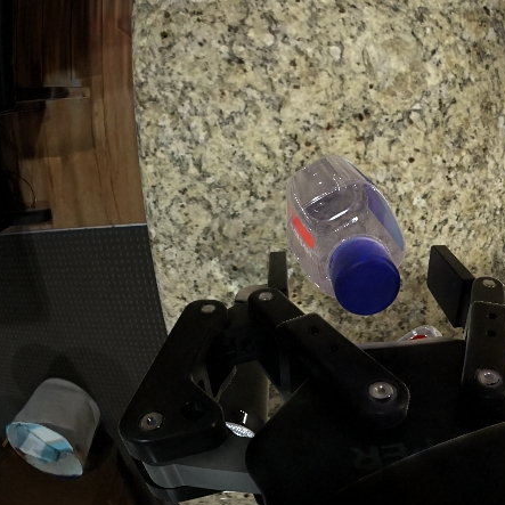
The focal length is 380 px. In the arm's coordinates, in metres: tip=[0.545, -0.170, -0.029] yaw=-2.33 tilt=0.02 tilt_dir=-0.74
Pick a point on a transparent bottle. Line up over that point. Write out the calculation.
Transparent bottle: at (336, 213)
Spot straight below the gripper: (342, 231)
Gap right in the image ≈ -0.005 m
Gap up in the image ≈ 0.016 m
Image right, in the arm's axes = (cos(yaw), sin(yaw)) = (cos(-2.33), sin(-2.33)) = (-0.688, -0.725)
Image up, in the arm's axes = (-sin(yaw), cos(yaw)) = (0.725, -0.688)
Move = gap right × image right + gap up × image up = -0.005 × (-0.688, -0.725) + 0.016 × (0.725, -0.688) = (0.015, -0.007) m
Target = tip + move = (0.545, -0.170) + (0.015, -0.007) = (0.560, -0.177) m
Length of the move = √(0.015² + (-0.007)²) = 0.017 m
Lined up before moving (within 0.02 m)? 0.017 < 0.02, so yes
